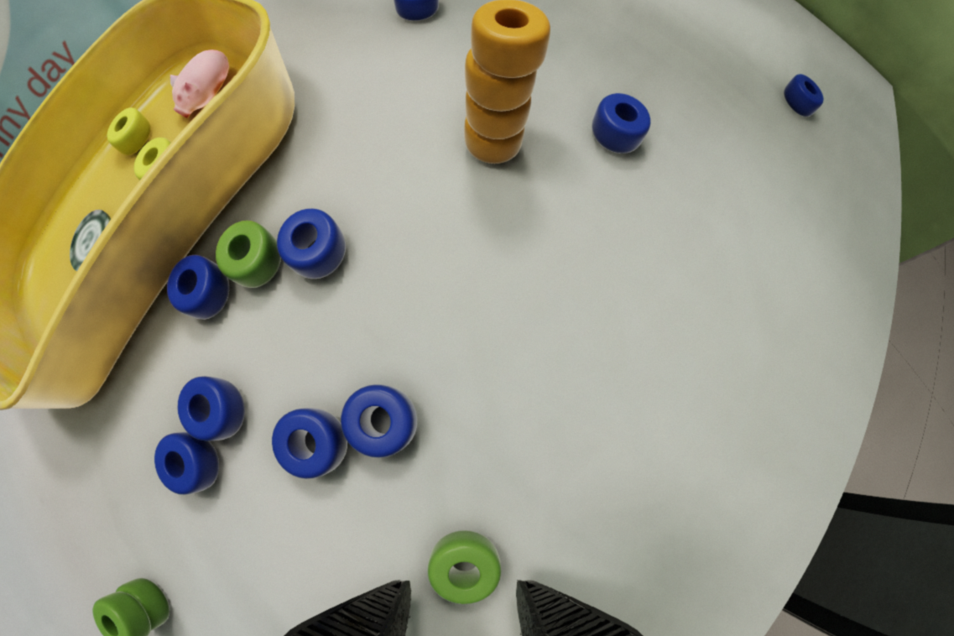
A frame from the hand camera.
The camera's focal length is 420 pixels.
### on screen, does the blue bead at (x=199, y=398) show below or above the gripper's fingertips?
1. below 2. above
2

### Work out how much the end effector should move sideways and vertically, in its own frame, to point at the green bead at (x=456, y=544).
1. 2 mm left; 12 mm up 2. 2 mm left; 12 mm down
1

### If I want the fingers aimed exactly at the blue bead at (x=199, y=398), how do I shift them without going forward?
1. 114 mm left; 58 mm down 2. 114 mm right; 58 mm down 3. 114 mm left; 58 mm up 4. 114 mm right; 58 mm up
3

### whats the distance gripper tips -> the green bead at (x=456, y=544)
17 mm

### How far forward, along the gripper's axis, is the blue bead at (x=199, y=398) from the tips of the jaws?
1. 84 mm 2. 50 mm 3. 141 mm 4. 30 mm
4

